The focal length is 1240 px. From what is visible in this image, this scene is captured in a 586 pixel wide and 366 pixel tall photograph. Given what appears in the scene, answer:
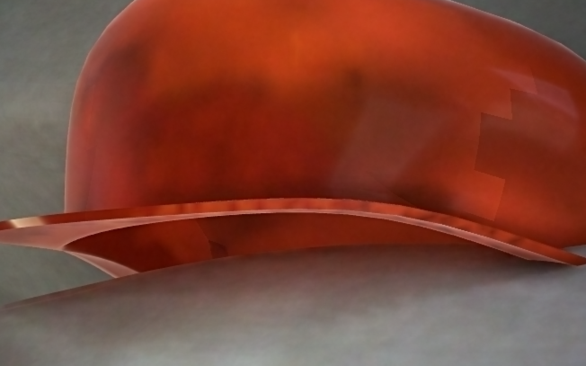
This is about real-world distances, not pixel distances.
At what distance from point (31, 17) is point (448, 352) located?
35.4 centimetres

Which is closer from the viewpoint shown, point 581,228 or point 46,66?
point 581,228

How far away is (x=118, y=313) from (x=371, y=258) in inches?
2.92

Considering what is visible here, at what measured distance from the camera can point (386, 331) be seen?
0.307 m

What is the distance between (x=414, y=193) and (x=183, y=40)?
7.9cm

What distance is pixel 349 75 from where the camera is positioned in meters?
0.317

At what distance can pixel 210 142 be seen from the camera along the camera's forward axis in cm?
32.1

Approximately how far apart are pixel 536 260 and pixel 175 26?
0.117 m

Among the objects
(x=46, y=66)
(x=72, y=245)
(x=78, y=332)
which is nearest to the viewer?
(x=78, y=332)

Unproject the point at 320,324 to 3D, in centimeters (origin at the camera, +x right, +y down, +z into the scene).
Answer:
(0.7, 3.6, 31.7)

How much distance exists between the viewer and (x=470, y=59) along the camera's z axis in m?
0.322

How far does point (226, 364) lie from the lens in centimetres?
31.8

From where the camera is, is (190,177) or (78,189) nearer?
(190,177)

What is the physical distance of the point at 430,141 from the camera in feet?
1.026

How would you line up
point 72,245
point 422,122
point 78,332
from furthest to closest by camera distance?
1. point 72,245
2. point 78,332
3. point 422,122

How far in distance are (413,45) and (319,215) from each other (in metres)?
0.166

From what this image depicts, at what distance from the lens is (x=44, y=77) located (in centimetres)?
54.8

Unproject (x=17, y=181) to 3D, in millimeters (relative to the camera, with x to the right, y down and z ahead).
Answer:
(-128, -1, 573)

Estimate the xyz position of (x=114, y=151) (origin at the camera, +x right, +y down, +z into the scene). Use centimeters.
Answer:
(-5.0, -0.9, 34.9)

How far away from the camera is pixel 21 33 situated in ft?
1.901

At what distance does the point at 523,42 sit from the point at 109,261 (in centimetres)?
19.9

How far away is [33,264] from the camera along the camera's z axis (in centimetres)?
60.2

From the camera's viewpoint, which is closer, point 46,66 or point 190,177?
point 190,177
